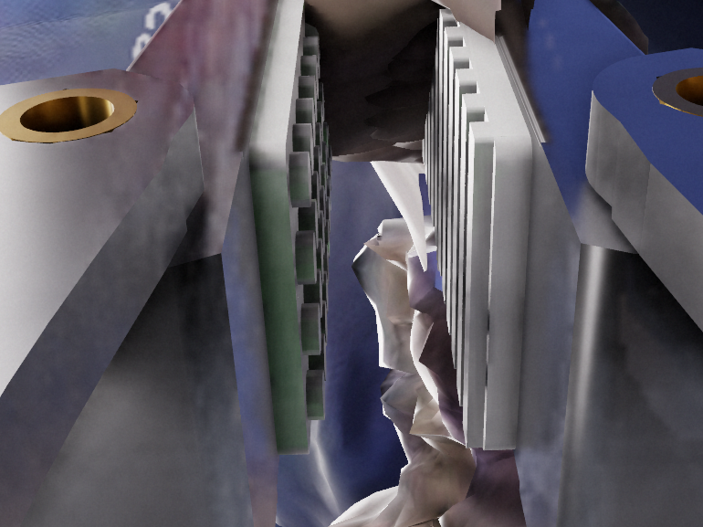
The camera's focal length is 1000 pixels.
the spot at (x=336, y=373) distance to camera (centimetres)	65.0
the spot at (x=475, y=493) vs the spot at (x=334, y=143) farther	spot at (x=475, y=493)
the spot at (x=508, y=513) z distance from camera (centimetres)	45.7
